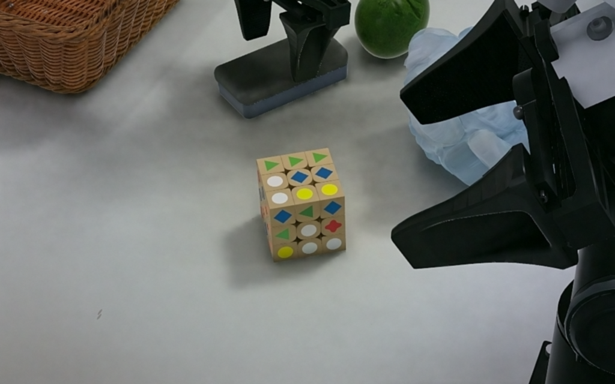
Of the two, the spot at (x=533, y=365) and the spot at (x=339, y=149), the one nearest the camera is the spot at (x=533, y=365).
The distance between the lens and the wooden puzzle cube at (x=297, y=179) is 84 cm.
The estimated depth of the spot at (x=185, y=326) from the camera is 81 cm.
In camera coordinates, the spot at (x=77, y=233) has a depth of 89 cm.
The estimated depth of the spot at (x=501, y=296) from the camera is 83 cm.
